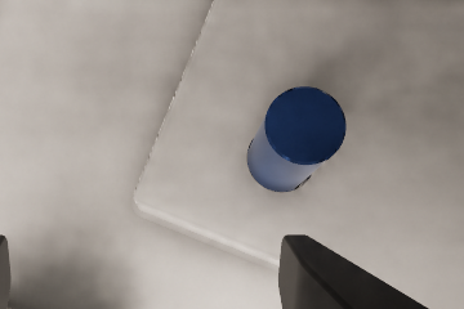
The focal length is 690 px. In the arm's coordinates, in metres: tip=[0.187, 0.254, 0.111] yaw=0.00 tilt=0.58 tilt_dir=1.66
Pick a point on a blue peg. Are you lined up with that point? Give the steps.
Blue peg: pixel (307, 122)
Going straight down, the gripper lands at: (156, 269)
Gap right in the picture ≈ 0.032 m
Gap up in the picture ≈ 0.028 m
Picture right, in the arm's axes = (cos(yaw), sin(yaw)) = (cos(0.00), sin(0.00)) = (1.000, 0.000)
Picture up, in the arm's axes = (-sin(yaw), cos(yaw)) = (0.000, 1.000)
Move = gap right · picture right + gap up · picture up = 0.032 · (1.000, 0.000) + 0.028 · (0.000, 1.000) = (0.032, 0.028) m
New position = tip + move = (0.187, 0.254) + (0.032, 0.028) = (0.219, 0.282) m
Distance to move = √(0.032² + 0.028²) = 0.043 m
Lined up (within 0.02 m)? 0.043 ≥ 0.02, so no
